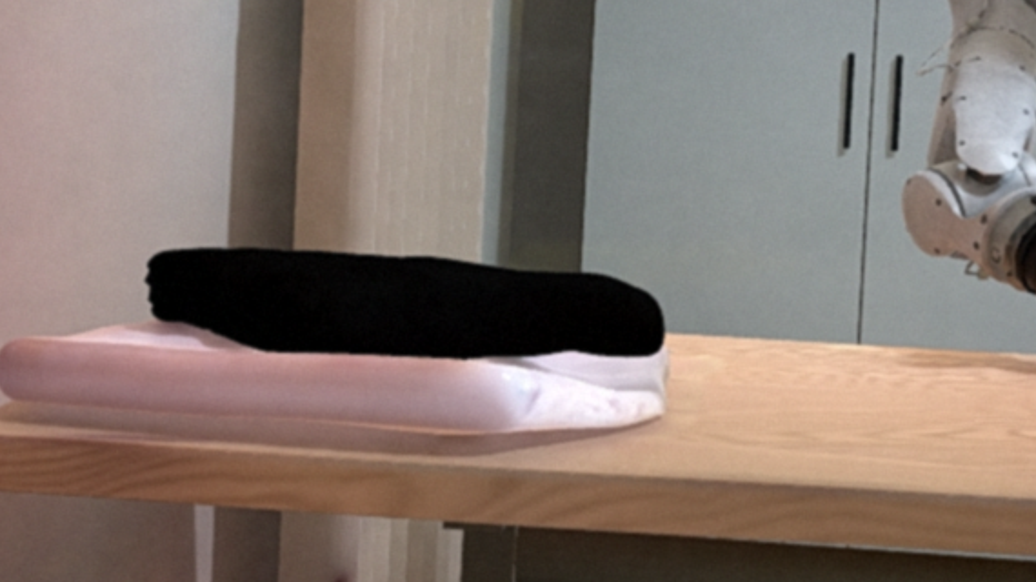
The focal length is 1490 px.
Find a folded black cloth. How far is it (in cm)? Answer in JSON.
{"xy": [440, 306], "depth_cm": 71.7}
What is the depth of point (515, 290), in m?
0.738
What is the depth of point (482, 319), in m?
0.729
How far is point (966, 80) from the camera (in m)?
1.276
